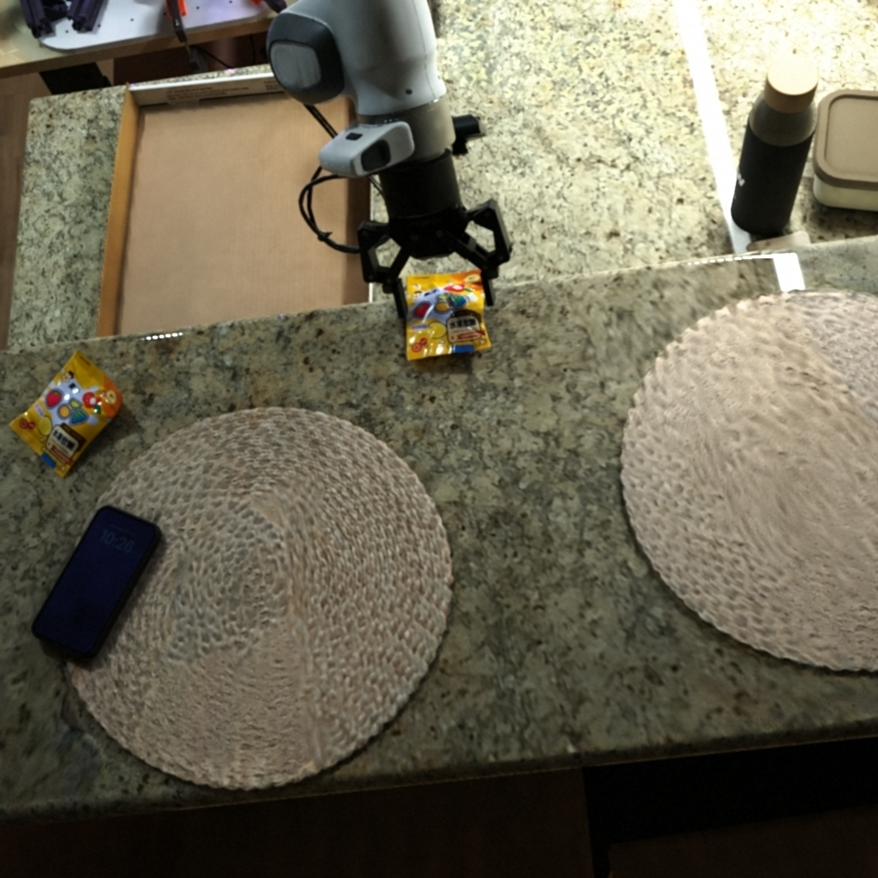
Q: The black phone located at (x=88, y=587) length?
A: I'd guess 5.7 in.
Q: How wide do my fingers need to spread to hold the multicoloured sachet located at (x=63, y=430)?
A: It's about 4.2 in across.
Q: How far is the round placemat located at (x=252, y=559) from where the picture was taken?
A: The camera is 43.2 in from the round placemat located at (x=252, y=559).
